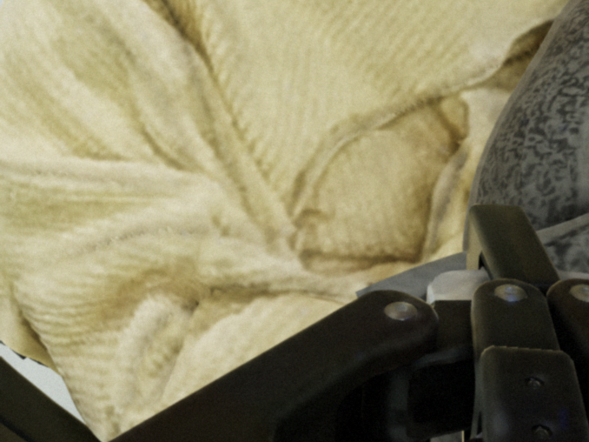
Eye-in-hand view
If the hand keeps moving straight where it points, how far until the fingertips are level with the point at (97, 127) in centimeters? Tell me briefly.
About 14.1 cm along the axis.

Is the point at (206, 92) less than 30 cm from the gripper's fingertips? Return a boolean.
True

What lateral correction lines the TCP up with the point at (97, 127) in centimeters? Tell me briefly.
Just about 13.3 cm to the left.

Distance the end effector must still advance to draw even with the point at (466, 56) in centimeters? Tell me briefly.
About 17.1 cm.

